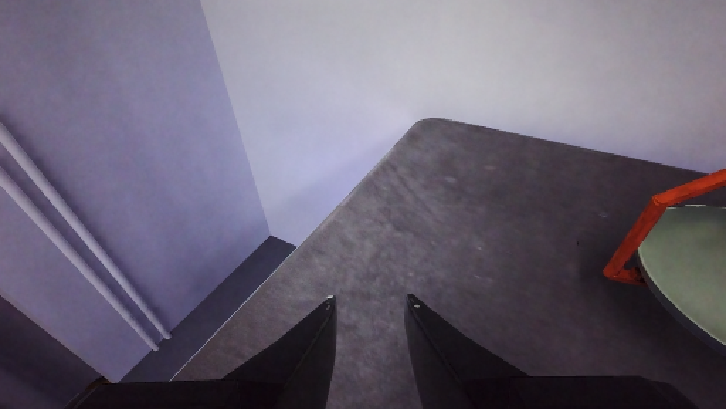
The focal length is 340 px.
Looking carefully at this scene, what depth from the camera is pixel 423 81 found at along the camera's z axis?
2.481ft

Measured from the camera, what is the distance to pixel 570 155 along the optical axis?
2.100 feet

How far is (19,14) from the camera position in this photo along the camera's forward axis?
64.4cm

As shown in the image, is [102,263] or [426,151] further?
[102,263]

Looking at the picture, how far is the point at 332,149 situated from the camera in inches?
40.42

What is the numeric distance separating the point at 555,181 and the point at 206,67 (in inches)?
38.72

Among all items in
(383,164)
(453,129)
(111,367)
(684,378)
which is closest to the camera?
(684,378)

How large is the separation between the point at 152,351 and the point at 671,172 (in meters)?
1.485

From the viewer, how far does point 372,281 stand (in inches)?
17.22

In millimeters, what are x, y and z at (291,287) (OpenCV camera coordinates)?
(-92, 106, 435)

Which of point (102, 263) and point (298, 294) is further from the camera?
point (102, 263)

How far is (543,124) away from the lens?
2.241ft

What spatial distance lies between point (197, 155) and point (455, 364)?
116.2cm

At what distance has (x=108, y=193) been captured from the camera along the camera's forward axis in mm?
882

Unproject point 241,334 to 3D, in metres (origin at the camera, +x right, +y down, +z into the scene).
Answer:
(-0.139, 0.149, 0.388)

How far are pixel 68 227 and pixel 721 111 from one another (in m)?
1.336

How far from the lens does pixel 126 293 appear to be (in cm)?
101.3
